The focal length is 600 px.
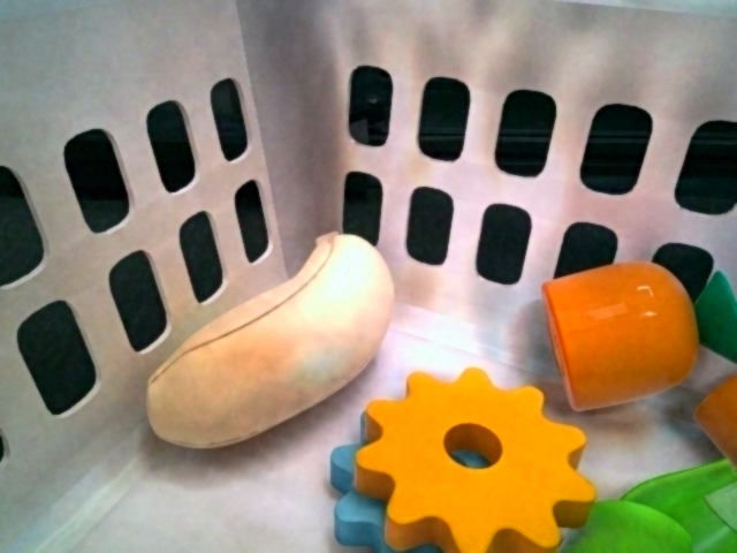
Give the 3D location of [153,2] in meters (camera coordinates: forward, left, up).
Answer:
(0.146, 0.053, 0.067)

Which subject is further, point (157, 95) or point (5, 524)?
point (157, 95)

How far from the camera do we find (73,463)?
14.3cm

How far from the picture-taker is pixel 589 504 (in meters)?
0.12

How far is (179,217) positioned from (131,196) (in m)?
0.02

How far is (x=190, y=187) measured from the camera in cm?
16.6

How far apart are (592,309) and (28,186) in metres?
0.13

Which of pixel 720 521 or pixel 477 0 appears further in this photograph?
pixel 477 0

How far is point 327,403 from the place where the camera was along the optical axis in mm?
171

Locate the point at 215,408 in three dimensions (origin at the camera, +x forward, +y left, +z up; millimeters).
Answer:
(140, 36, -31)

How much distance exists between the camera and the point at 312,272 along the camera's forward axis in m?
0.17

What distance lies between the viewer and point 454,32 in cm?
16.9

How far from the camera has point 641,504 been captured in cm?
13.6

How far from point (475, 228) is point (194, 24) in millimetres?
100

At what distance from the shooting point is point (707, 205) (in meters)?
0.30

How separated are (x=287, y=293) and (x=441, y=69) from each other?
0.261ft

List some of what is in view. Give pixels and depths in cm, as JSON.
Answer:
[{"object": "toy banana", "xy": [274, 331], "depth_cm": 14.7}]

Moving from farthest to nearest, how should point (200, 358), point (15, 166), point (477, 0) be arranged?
point (477, 0)
point (200, 358)
point (15, 166)
